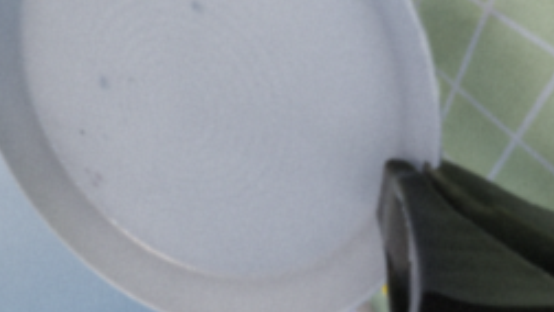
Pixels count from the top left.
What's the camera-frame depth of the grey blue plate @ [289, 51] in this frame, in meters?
0.129 meters

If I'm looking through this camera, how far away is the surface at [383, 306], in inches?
18.4 inches

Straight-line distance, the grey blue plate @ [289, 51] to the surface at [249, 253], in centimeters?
8.9 centimeters

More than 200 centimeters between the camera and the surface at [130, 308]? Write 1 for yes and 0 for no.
0

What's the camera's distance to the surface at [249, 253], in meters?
0.176 meters

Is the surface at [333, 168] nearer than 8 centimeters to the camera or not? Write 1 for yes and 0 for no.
0

